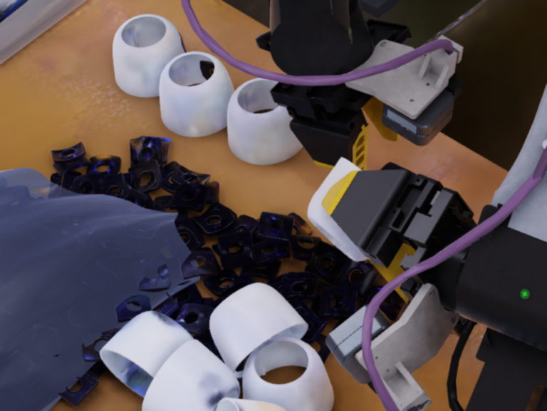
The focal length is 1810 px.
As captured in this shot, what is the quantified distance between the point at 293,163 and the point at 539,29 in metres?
0.415

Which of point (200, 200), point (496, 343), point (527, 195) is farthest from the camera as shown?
point (200, 200)

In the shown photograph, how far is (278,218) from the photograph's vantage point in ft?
4.697

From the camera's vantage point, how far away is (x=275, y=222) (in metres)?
1.445

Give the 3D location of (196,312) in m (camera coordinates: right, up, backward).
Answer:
(-0.059, -0.081, -1.375)

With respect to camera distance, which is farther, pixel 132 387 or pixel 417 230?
pixel 132 387

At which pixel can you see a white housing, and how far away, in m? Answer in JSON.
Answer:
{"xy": [184, 111], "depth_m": 1.515}

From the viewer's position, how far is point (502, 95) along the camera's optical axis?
1.818 m

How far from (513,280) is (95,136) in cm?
58.1

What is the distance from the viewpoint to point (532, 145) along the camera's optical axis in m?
1.054

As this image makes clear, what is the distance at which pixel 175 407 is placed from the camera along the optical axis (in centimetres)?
128.2

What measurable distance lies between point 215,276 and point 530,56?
54.3cm

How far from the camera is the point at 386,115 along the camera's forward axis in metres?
1.336

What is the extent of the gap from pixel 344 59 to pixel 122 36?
0.373 meters

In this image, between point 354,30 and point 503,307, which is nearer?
point 503,307

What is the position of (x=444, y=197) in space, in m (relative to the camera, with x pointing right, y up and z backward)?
(0.110, 0.005, -1.163)

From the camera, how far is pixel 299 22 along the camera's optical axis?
124.6 centimetres

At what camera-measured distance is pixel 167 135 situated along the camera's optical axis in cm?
153.7
